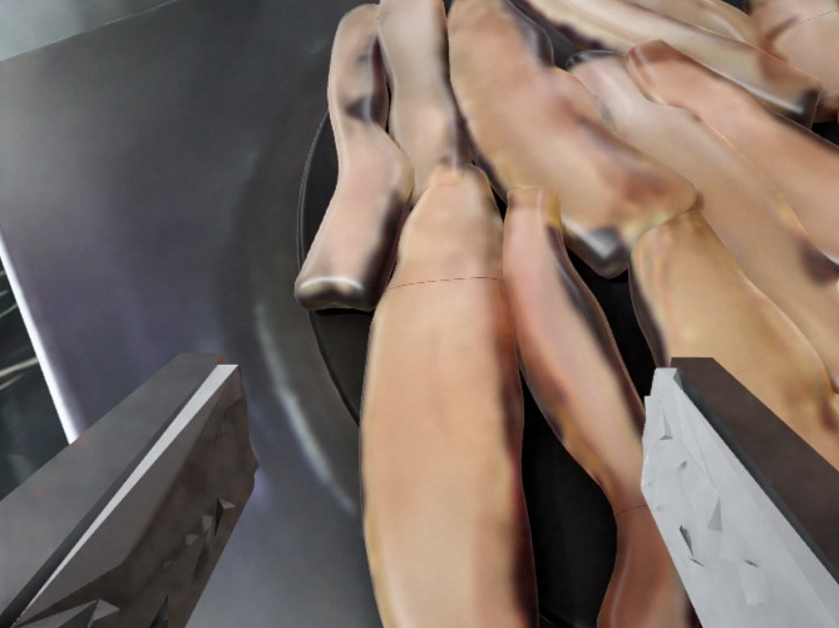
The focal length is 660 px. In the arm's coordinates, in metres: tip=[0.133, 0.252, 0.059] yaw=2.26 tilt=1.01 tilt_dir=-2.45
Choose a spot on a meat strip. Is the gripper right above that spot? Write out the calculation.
Meat strip: pixel (450, 248)
Going straight down, the gripper lands at: (450, 597)
Offset right in the picture ≈ -0.001 m
Offset up in the picture ≈ 0.087 m
Picture right, in the arm's axes = (cos(yaw), sin(yaw)) = (cos(2.26), sin(2.26)) = (-0.636, 0.772)
Picture up, in the arm's axes = (-sin(yaw), cos(yaw)) = (-0.772, -0.636)
Move = offset right * picture right + offset up * picture up = -0.001 * (-0.636, 0.772) + 0.087 * (-0.772, -0.636) = (-0.067, -0.056) m
New position = tip + move = (0.133, 0.252) + (-0.067, -0.056) = (0.066, 0.196) m
Length of the move = sqrt((-0.067)^2 + (-0.056)^2) = 0.087 m
Lined up (within 0.02 m)? 0.087 >= 0.02, so no
